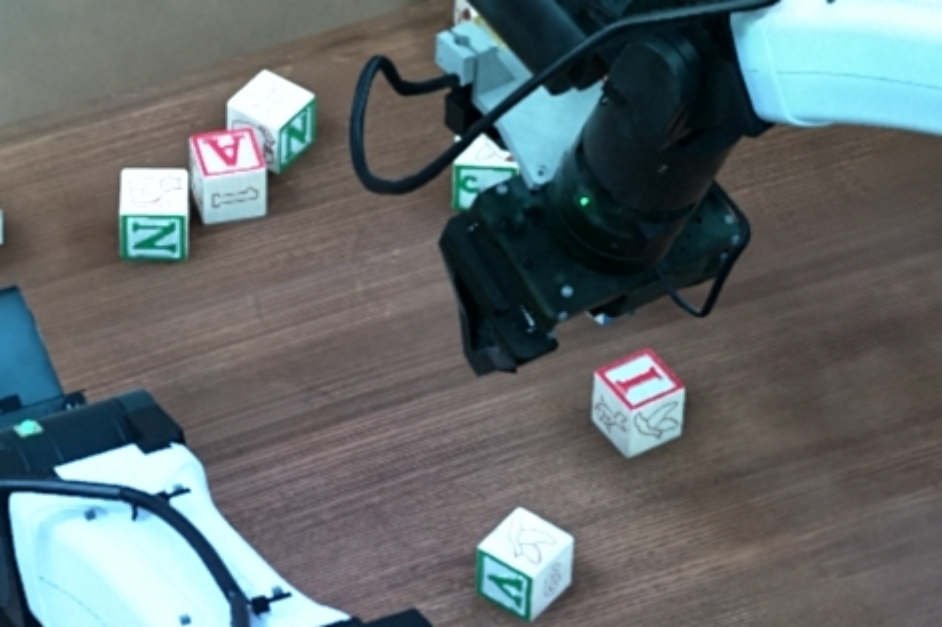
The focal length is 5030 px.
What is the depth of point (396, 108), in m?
2.398
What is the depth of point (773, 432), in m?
2.257
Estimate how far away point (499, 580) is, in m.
2.161
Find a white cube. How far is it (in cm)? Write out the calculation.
Position in the image: (232, 170)
Endpoints: (222, 131), (234, 219)
Apparent size = √((234 - 222)² + (219 - 131)²) = 89 px
Actual size ≈ 4.1 cm
Distance from the camera = focal length × actual size / apparent size = 5030 × 4.1 / 89 = 231.7 cm
